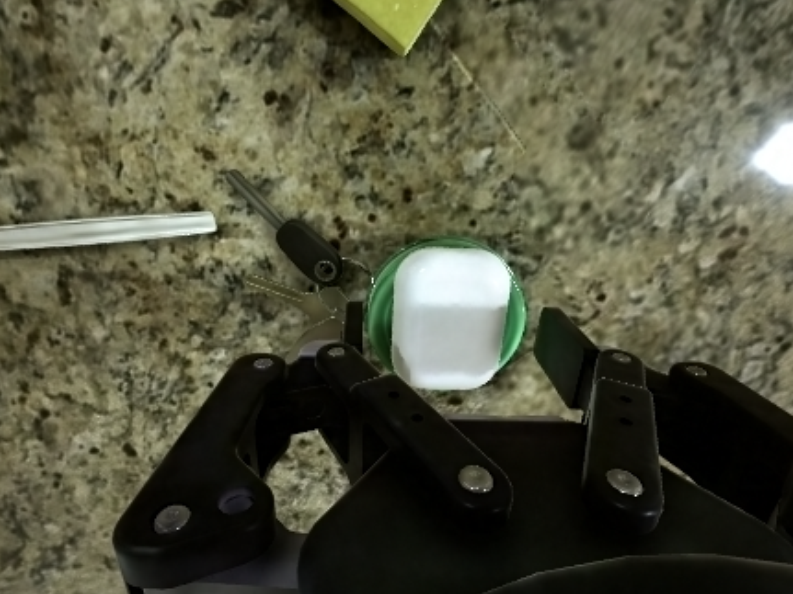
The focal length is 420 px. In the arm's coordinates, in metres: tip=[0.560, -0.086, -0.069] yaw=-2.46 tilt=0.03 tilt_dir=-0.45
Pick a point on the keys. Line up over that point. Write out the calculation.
Keys: pixel (324, 309)
Where the gripper would land: (445, 312)
Error right in the picture: about -0.053 m
Error up in the picture: about -0.007 m
Picture right, in the arm's axes = (cos(yaw), sin(yaw)) = (cos(-2.46), sin(-2.46)) = (-0.777, -0.630)
Picture up, in the arm's axes = (-sin(yaw), cos(yaw)) = (0.630, -0.777)
Move = error right * picture right + error up * picture up = -0.053 * (-0.777, -0.630) + (-0.007) * (0.630, -0.777) = (0.037, 0.039) m
New position = tip + move = (0.560, -0.086) + (0.037, 0.039) = (0.597, -0.047) m
Length of the move = sqrt(0.037^2 + 0.039^2) = 0.054 m
Already lined up (within 0.02 m)? 0.054 >= 0.02, so no
